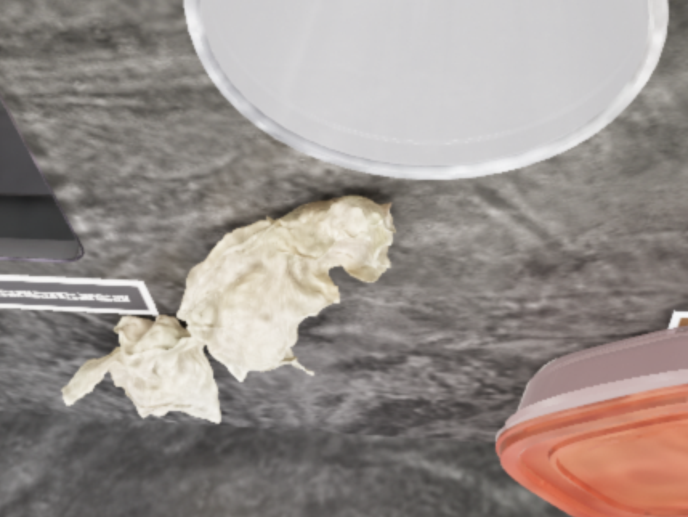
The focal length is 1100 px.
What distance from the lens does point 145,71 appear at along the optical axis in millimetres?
411

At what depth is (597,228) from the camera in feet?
1.531

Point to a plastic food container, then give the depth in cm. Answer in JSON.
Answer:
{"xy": [597, 371], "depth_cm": 52.9}

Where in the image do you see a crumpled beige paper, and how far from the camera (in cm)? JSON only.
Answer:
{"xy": [263, 296], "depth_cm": 46.4}

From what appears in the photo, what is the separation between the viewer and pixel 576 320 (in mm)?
534

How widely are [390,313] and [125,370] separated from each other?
14.6 cm

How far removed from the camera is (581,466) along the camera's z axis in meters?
0.562

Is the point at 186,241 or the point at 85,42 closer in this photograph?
the point at 85,42

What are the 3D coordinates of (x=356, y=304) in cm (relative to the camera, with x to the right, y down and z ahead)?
(0.6, 2.3, 54.4)

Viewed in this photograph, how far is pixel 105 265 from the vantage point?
0.539m

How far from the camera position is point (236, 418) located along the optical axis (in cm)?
68.3

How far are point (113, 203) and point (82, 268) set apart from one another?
67 mm

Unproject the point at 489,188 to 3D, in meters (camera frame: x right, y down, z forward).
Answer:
(0.060, -0.029, 0.451)

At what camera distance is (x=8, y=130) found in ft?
2.762

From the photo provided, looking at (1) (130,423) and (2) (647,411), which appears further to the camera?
(1) (130,423)

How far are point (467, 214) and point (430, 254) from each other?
3.7 centimetres

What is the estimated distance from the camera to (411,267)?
0.509m

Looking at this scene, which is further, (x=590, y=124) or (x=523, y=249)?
(x=523, y=249)

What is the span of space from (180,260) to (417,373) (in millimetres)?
153
